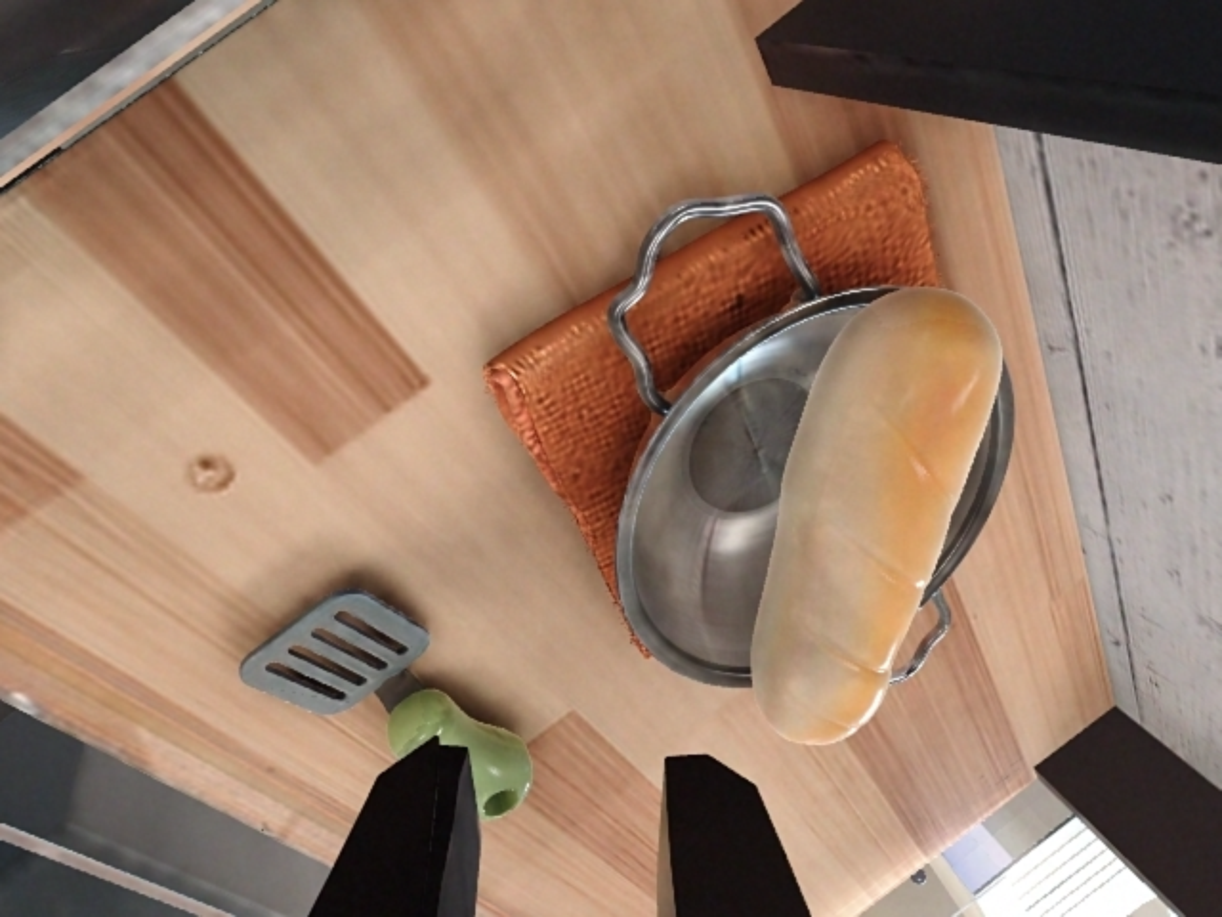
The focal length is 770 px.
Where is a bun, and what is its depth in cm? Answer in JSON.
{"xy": [898, 398], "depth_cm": 13.0}
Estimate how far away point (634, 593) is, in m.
0.16
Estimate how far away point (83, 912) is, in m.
0.42
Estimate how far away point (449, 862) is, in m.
0.08
